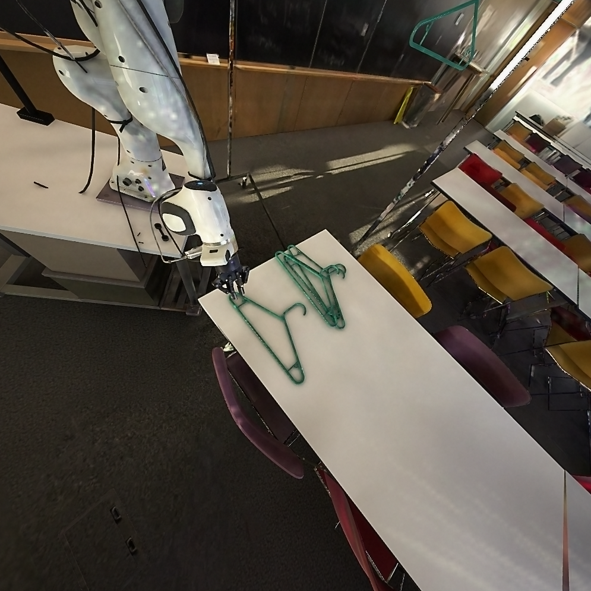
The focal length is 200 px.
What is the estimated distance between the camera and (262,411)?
0.92 m

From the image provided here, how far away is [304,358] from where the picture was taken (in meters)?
0.73

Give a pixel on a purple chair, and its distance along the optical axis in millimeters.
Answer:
[282,457], 619 millimeters

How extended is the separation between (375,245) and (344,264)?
28.0 centimetres

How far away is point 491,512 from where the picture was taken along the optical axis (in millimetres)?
687

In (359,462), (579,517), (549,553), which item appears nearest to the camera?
(359,462)

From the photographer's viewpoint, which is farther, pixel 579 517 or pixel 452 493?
pixel 579 517

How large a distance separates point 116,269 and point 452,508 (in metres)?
1.60

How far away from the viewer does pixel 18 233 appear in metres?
0.71

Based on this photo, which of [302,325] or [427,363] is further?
[427,363]

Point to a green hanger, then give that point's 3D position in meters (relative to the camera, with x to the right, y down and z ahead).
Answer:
(282, 365), at (-0.044, 0.245, 0.692)

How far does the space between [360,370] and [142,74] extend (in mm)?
945

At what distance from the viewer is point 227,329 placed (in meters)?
0.70

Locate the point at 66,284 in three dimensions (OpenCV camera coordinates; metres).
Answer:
(-1.155, -0.054, 1.000)

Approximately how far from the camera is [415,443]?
2.346 ft

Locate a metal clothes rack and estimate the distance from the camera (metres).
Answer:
[464, 120], 0.691 metres

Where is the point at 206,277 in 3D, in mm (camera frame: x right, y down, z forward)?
(-652, -131, 1462)

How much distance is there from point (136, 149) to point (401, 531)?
146.5 cm

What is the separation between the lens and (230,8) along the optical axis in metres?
1.05

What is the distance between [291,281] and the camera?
86.9cm
